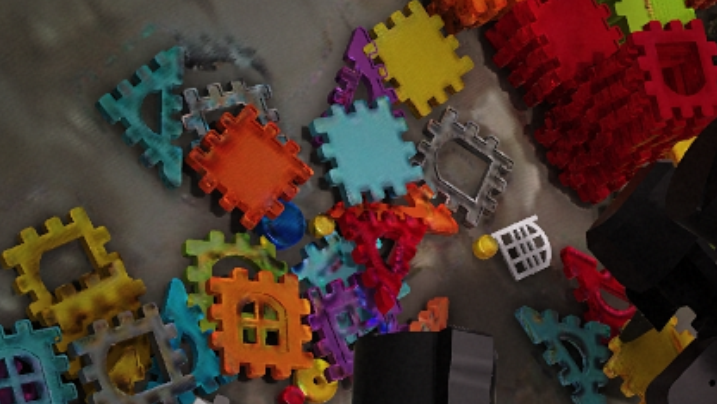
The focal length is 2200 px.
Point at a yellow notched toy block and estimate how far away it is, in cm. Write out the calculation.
Pixel: (68, 318)
Opposite edges: (53, 346), (127, 274)
Apparent span = sqrt((127 - 53)^2 + (346 - 274)^2) = 103 px
Actual span: about 5.2 cm
Depth = focal length * actual span / apparent span = 2200 * 5.2 / 103 = 111.1 cm
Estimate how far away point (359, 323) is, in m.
1.12
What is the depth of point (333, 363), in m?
1.11
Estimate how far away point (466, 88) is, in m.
1.21
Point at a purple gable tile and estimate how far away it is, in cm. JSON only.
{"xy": [359, 71], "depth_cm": 116.5}
